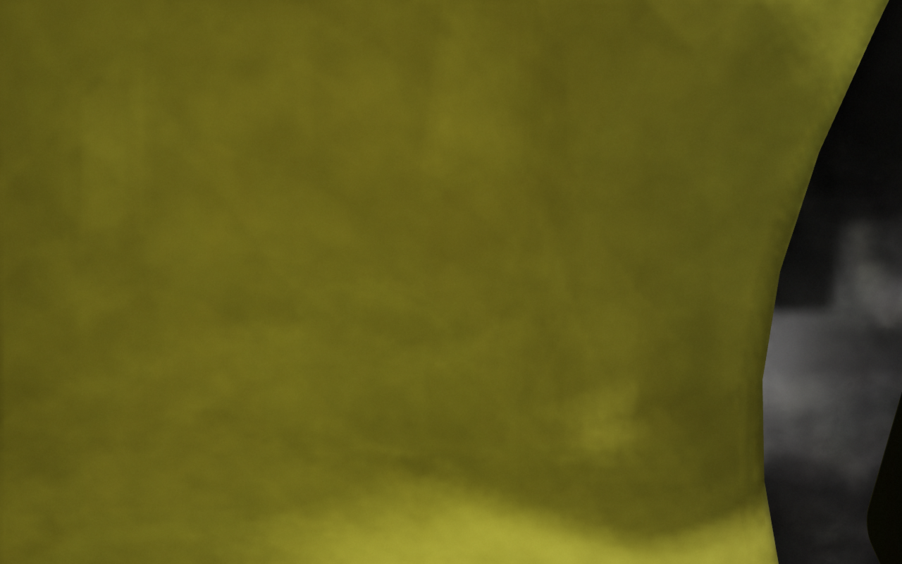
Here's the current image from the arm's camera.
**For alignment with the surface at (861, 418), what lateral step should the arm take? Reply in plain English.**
The arm's lateral step to align the jaws with the surface at (861, 418) is 0.051 m to the right.

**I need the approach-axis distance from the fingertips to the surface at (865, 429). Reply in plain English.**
Projected onto the approach axis, the distance from the fingertips to the surface at (865, 429) comes to 0.008 m.

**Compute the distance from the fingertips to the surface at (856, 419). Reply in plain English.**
The gap between the jaw tips and the surface at (856, 419) is about 0.054 m.

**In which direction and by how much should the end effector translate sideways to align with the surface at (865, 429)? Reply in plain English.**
To be in line with the surface at (865, 429), the fingertips should slide 0.052 m to the right.

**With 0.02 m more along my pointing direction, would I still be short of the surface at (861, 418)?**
no

